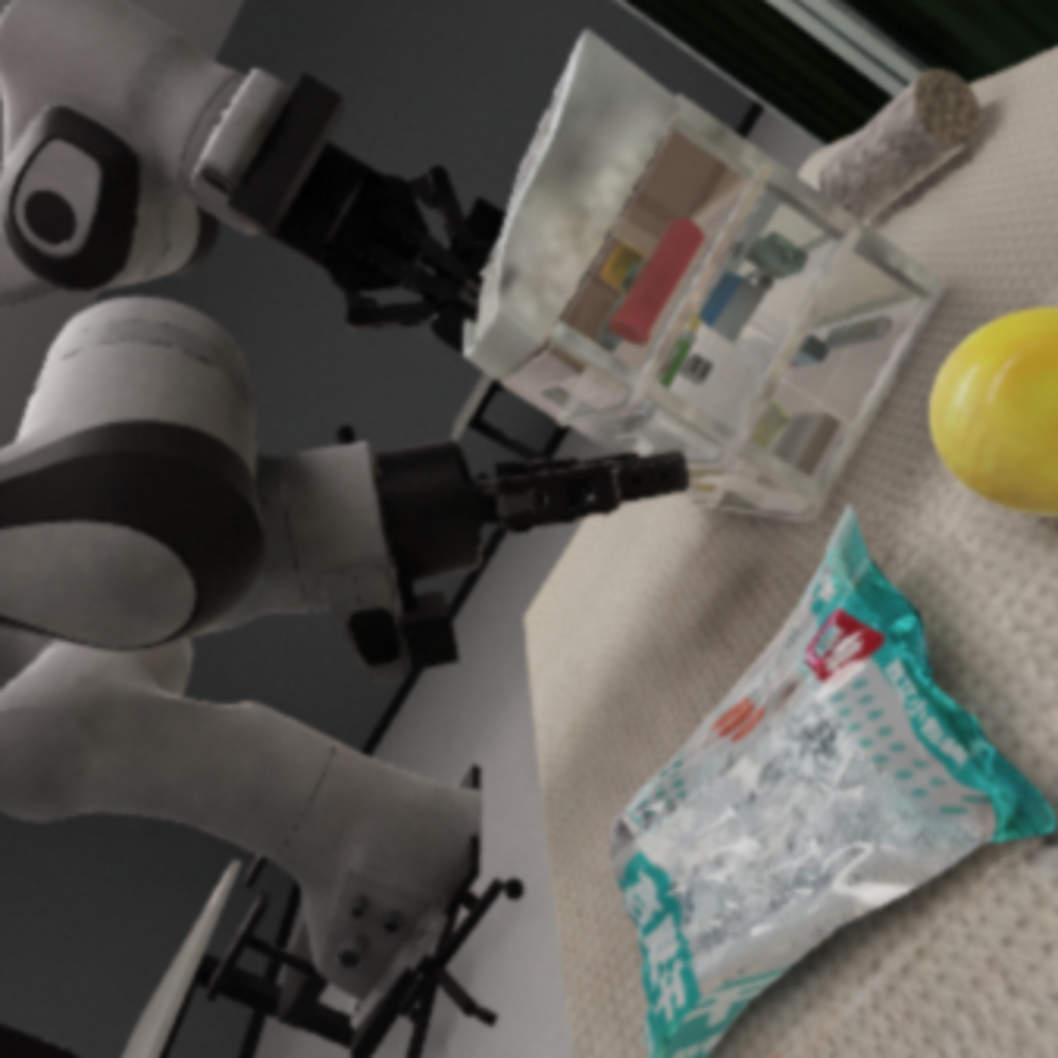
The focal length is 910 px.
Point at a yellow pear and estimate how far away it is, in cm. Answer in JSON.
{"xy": [996, 395], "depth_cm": 30.4}
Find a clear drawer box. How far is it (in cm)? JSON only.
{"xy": [834, 308], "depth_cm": 52.1}
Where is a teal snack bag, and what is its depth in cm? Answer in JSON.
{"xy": [806, 762], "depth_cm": 34.6}
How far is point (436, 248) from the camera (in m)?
0.61
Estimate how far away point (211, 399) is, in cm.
39.0
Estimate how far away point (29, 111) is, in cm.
55.8
